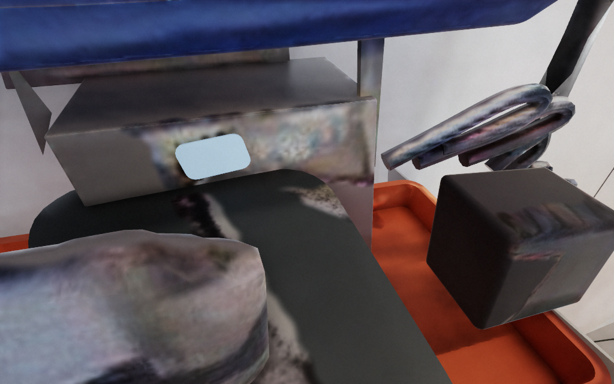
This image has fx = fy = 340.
Under 340 mm from the camera, the black box at (491, 274)?
yes
Compared to the coiled cords at (494, 143), how much farther from the lens is the surface at (459, 309) in millimetres?
38 mm
What's the camera's distance to the surface at (269, 261) in millimetres?
142 mm
